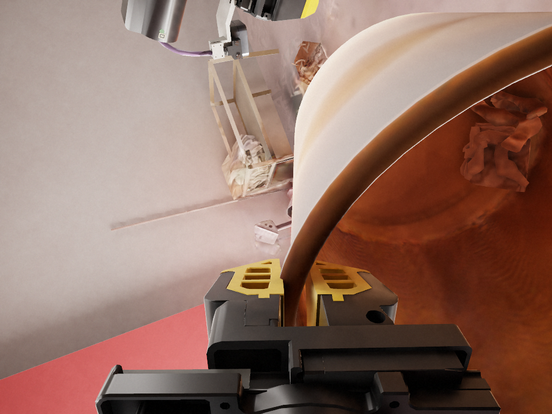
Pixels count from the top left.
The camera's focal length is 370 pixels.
Tell me the distance from the viewpoint to the spot at (183, 13). Use m. Tell me briefly. Roughly 0.48 meters from the viewpoint.
Can you tell me which is farther away, the spot at (535, 393) or the spot at (489, 254)? Tell me briefly. The spot at (489, 254) is the more distant one.
please estimate depth for the spot at (411, 224)
Use m. Tell me briefly. It's 0.40 meters away.
Order the spot at (402, 56) and the spot at (350, 344) by distance to the camera: which is closest? Tell me briefly. The spot at (350, 344), I think.
